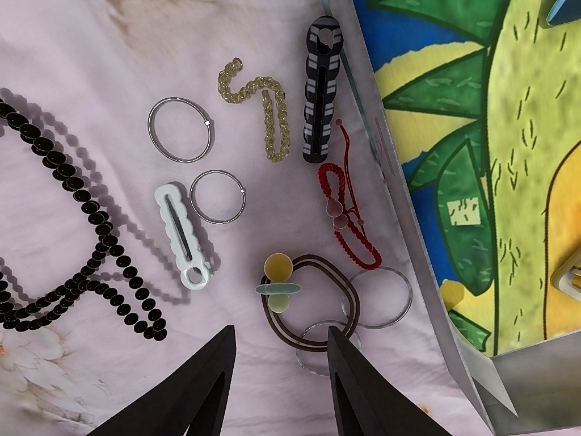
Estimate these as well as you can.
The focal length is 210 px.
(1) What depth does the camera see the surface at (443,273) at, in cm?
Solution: around 12 centimetres
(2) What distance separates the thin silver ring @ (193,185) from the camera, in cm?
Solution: around 11 centimetres
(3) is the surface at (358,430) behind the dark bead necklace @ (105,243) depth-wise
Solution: no
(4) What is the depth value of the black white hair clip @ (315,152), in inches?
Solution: around 4 inches
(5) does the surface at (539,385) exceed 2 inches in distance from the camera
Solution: yes
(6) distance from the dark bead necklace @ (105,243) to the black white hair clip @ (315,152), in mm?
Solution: around 115 millimetres
